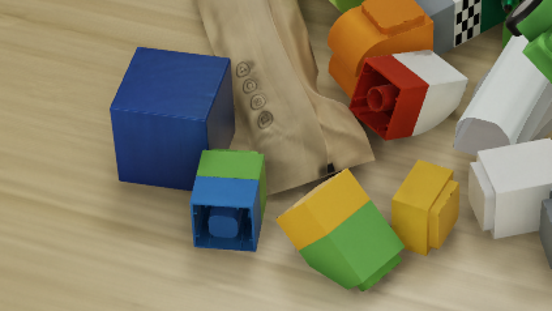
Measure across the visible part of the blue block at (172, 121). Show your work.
True span ≈ 7.1 cm
Opposite edges: (164, 188), (181, 52)
Apparent span = √((181 − 164)² + (188 − 52)²) = 137 px
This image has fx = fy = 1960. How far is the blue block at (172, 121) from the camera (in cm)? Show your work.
Depth = focal length × true span / apparent span = 1960 × 7.1 / 137 = 101.6 cm
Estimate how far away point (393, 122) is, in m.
1.019
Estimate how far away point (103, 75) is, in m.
1.091
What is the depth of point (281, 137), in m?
1.023
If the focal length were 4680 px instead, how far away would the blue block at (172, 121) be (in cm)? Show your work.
Depth = focal length × true span / apparent span = 4680 × 7.1 / 137 = 242.5 cm
